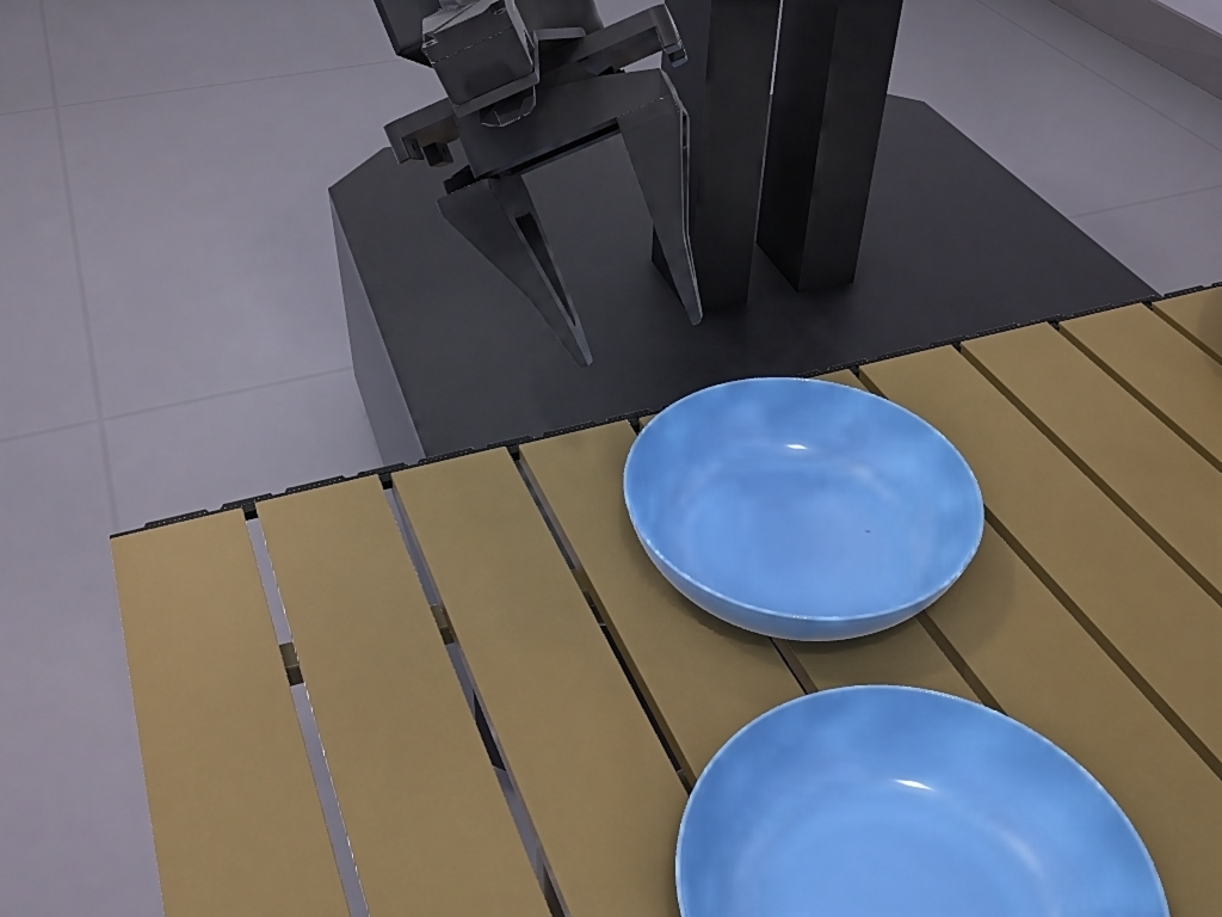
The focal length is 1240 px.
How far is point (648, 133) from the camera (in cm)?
40.3
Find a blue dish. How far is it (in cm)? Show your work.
Pixel: (745, 472)
Opposite edges: (624, 487), (982, 532)
Size in pixels = sqrt((982 - 624)**2 + (532 - 487)**2) = 361 px
True size ~ 13.4 cm
Depth = focal length * true size / size in pixels = 1240 * 13.4 / 361 = 46.0 cm
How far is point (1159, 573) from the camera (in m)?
0.48
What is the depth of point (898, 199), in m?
1.10
